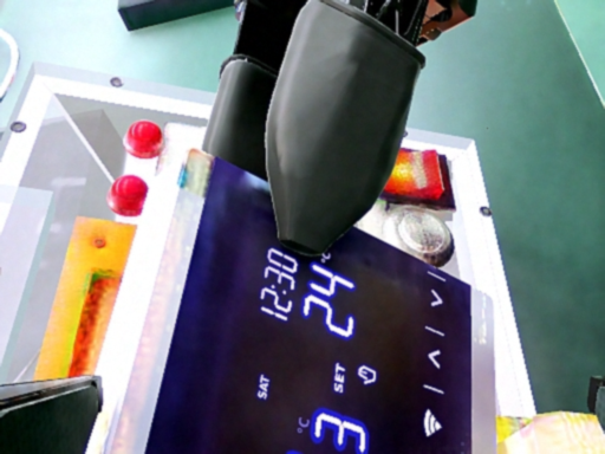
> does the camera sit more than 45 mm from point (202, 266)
Yes.
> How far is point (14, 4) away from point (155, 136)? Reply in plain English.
roughly 397 mm
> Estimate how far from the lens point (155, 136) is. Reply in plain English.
195 mm or so.
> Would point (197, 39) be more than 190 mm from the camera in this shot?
Yes.
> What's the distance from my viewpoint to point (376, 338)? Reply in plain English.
126 mm, roughly.
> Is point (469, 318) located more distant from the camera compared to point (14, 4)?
No.
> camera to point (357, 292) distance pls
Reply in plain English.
Close to 127 mm.
